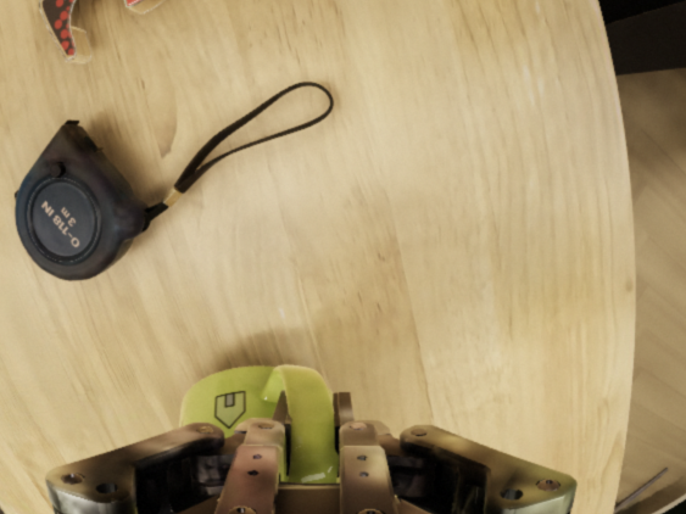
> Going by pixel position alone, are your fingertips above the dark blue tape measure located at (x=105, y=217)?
no
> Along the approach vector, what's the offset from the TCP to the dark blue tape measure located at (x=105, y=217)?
0.8 centimetres
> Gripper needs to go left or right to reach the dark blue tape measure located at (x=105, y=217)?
left
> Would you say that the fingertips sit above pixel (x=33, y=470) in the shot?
yes
